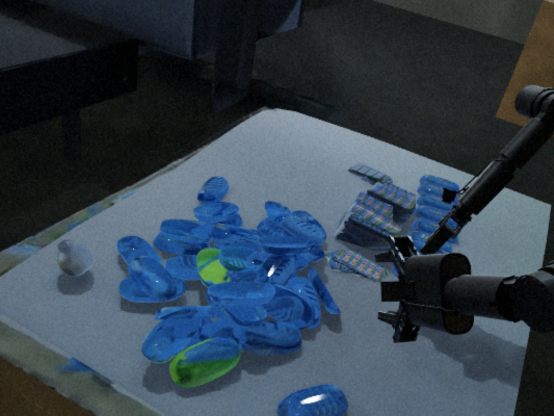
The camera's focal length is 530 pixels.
By my estimate, the spot at (x=264, y=270) is 0.98 meters from the camera.
Weighing the blue soap dish located at (x=330, y=301) against the spot at (x=147, y=337) for camera distance, the nearer is the spot at (x=147, y=337).
The z-distance from the camera to the spot at (x=180, y=271) is 1.01 meters.
Out of the spot at (x=432, y=264) and the spot at (x=443, y=237), closest to the camera is the spot at (x=432, y=264).
From where the picture was taken, the spot at (x=188, y=380) is about 0.79 meters away.
